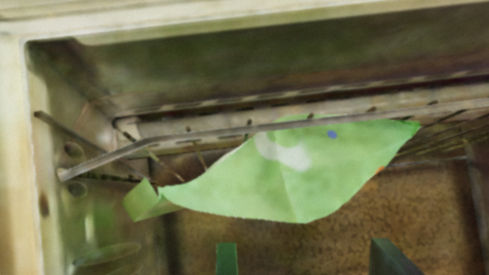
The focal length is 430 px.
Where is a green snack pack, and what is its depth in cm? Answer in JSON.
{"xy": [280, 160], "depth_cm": 13.5}
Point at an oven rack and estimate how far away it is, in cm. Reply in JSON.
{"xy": [73, 172], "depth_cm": 13.4}
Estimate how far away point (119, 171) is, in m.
0.239
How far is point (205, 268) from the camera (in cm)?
33.5
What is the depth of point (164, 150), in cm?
23.5
